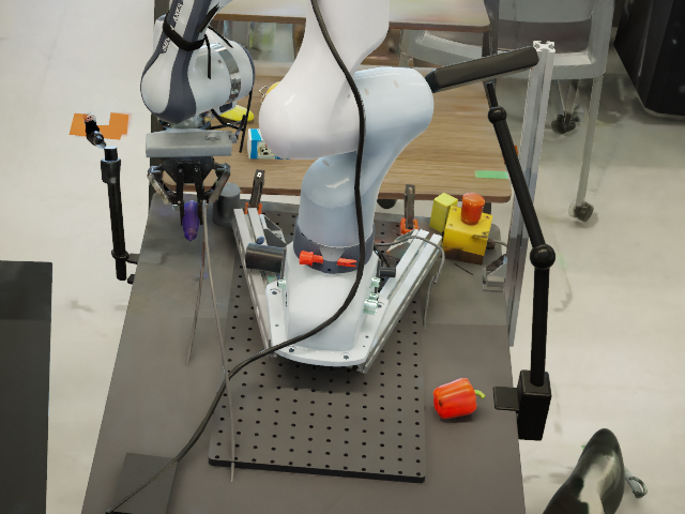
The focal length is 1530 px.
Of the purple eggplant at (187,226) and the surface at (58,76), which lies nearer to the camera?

The purple eggplant at (187,226)

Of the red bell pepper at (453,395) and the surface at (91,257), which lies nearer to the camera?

The red bell pepper at (453,395)

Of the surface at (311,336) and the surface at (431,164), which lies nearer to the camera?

The surface at (311,336)

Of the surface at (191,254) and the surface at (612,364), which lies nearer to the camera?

The surface at (191,254)

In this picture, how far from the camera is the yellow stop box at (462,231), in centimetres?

Approx. 252 centimeters

